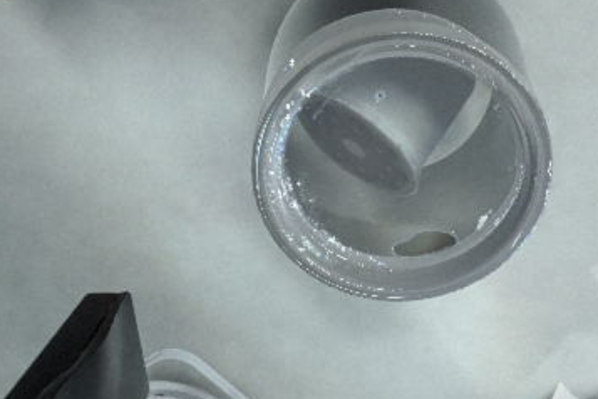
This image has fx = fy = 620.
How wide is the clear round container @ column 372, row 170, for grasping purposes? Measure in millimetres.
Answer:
80 millimetres
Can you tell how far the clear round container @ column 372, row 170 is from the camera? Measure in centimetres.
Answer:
16.7 centimetres
